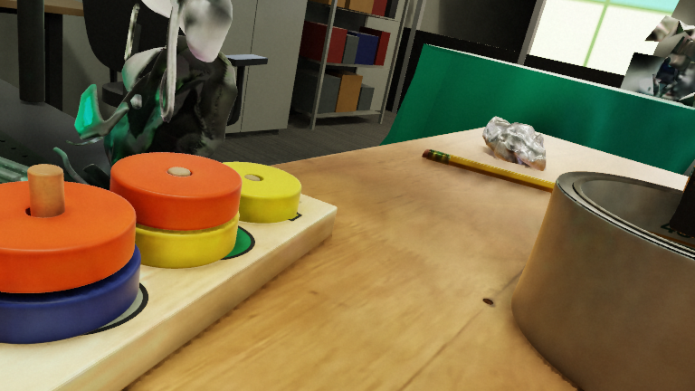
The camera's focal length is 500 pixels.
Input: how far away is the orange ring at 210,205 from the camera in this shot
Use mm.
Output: 134
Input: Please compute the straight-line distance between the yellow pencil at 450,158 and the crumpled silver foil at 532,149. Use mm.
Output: 88
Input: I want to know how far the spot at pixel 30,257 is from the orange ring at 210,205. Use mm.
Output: 47
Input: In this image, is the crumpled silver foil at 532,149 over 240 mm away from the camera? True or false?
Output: True.
